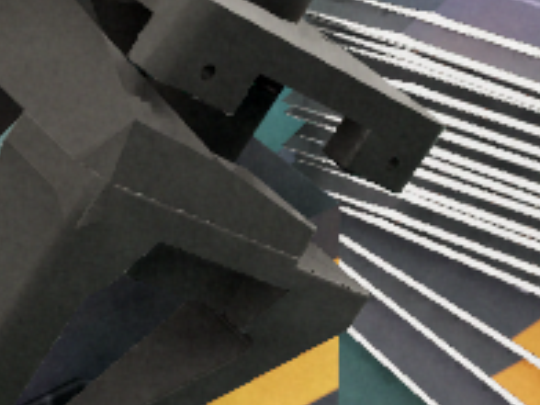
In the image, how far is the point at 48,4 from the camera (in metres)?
0.269

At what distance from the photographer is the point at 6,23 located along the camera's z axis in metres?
0.271

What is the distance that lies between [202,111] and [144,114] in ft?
0.192

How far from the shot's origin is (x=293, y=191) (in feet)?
1.116

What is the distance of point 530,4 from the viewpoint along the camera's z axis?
0.458 meters

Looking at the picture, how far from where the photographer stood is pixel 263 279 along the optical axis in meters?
0.278

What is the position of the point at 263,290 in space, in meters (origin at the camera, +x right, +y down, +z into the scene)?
(-0.001, 0.013, 0.285)

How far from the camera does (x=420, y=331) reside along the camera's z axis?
0.474 meters

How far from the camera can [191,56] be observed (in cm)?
25.3

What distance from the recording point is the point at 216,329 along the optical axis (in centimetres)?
29.7

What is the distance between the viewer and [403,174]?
293mm

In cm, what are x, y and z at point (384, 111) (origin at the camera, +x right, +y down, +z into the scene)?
(1.7, -1.4, 28.3)

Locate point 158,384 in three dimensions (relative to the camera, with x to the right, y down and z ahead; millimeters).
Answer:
(-17, 28, 296)

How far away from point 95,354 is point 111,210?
6.9cm
